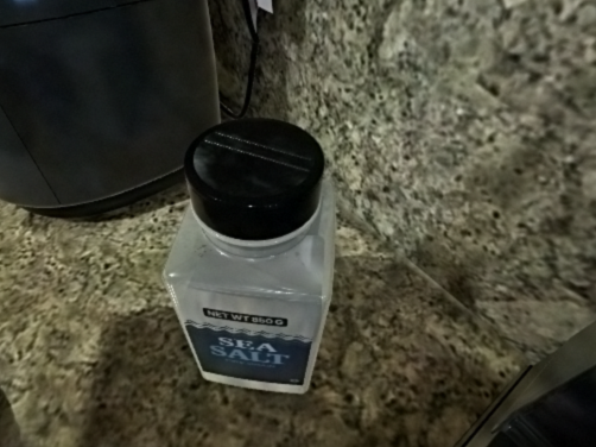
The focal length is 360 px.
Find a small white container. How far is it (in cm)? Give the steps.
Pixel: (252, 287)
Edges: (162, 280), (332, 287)
Span in the image = √((332 - 162)² + (287 - 280)²) = 170 px
True span ≈ 7.0 cm
Distance = focal length · true span / span in the image = 360 · 7.0 / 170 = 14.8 cm
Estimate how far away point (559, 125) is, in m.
0.177
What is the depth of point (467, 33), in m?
0.192
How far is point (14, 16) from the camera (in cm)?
21.2
